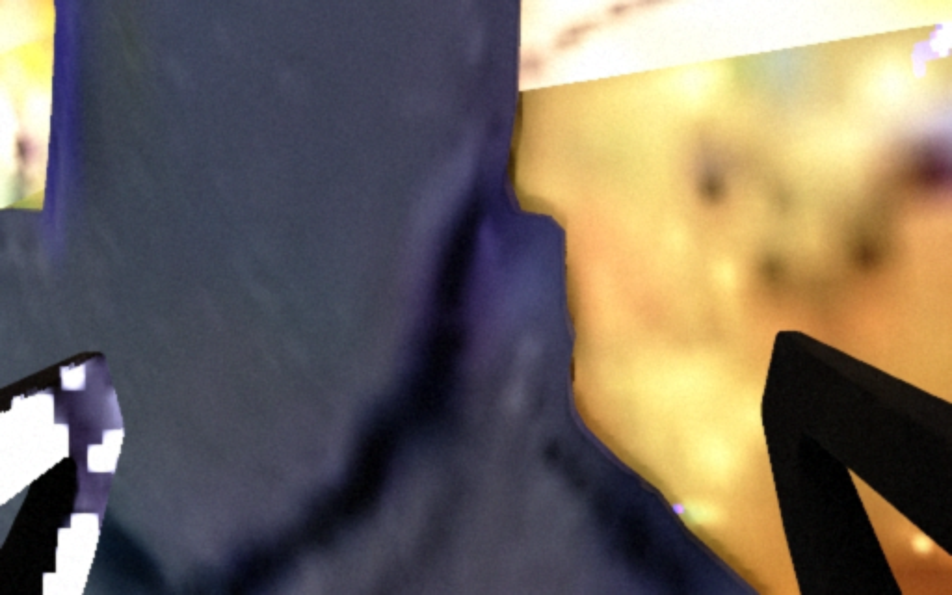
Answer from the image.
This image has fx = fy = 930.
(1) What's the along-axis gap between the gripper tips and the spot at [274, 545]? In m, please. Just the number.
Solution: 0.091
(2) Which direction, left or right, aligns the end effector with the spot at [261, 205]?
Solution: left
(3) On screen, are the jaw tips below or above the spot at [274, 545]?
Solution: Above.
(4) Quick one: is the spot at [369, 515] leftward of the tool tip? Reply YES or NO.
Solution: YES.
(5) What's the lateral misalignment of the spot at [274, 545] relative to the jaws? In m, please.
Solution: left: 0.055
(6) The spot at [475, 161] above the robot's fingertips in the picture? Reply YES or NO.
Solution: YES.
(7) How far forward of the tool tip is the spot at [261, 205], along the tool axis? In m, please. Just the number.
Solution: 0.113
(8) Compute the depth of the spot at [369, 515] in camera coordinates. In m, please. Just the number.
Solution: 0.258
